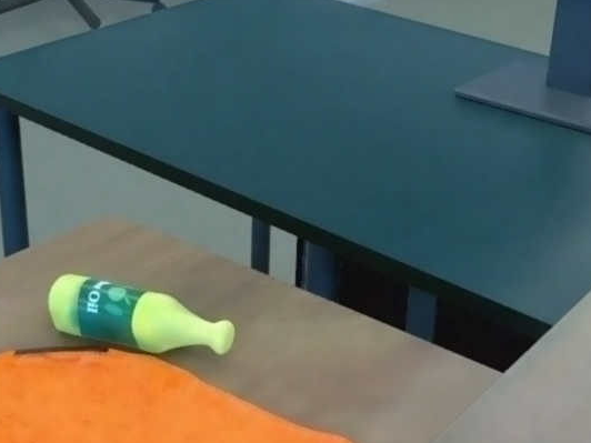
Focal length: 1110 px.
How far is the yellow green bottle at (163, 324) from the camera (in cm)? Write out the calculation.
Physical span ≈ 10.7 cm
Edge pixels: (49, 299), (233, 340)
Apparent span = √((233 - 49)² + (340 - 299)²) = 189 px
Depth = focal length × physical span / apparent span = 1110 × 10.7 / 189 = 62.8 cm
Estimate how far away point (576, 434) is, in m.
0.362
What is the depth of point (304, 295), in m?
0.686
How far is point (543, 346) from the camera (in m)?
0.409
